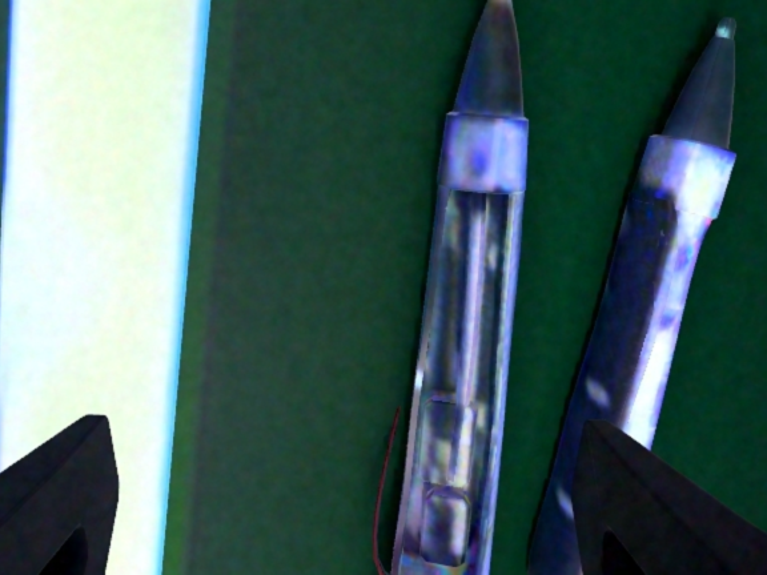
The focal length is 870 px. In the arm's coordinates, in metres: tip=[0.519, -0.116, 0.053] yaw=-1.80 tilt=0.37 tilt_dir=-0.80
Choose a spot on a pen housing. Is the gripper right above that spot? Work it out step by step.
Pen housing: at (472, 278)
Going straight down, the gripper lands at: (261, 271)
Error right in the picture: about 0.051 m
Error up in the picture: about 0.000 m
Picture right, in the arm's axes = (cos(yaw), sin(yaw)) = (cos(-1.80), sin(-1.80)) = (-0.227, -0.974)
Picture up, in the arm's axes = (-sin(yaw), cos(yaw)) = (0.974, -0.227)
Move = error right * picture right + error up * picture up = 0.051 * (-0.227, -0.974) + 0.000 * (0.974, -0.227) = (-0.012, -0.050) m
Target = tip + move = (0.519, -0.116) + (-0.012, -0.050) = (0.507, -0.166) m
Distance to move = sqrt((-0.012)^2 + (-0.050)^2) = 0.051 m
Lined up (within 0.02 m)? 0.051 >= 0.02, so no
